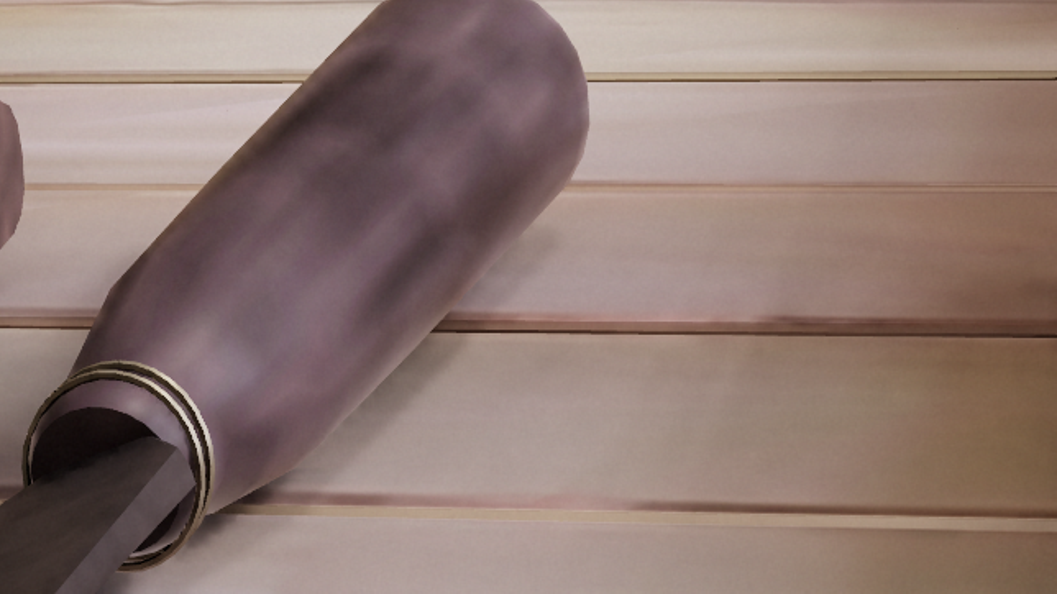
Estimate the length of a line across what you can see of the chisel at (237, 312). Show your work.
True size ≈ 3.8 cm
Opposite edges: (157, 237), (347, 415)
Size in the image = √((347 - 157)² + (415 - 237)²) = 260 px
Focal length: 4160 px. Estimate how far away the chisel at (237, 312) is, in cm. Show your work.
Depth = focal length · true size / size in the image = 4160 · 3.8 / 260 = 60.8 cm
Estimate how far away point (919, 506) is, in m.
0.583
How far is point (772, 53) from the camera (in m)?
0.833
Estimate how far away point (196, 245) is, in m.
0.595
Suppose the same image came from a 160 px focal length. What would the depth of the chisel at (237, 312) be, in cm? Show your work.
Depth = focal length · true size / size in the image = 160 · 3.8 / 260 = 2.3 cm
